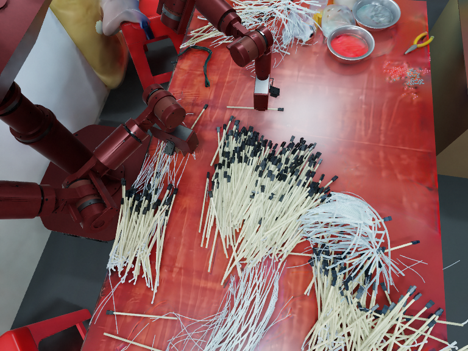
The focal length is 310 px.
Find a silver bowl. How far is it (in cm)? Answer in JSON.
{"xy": [347, 39], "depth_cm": 114.3}
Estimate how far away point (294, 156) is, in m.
0.946
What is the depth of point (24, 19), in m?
0.595
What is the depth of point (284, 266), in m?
0.876
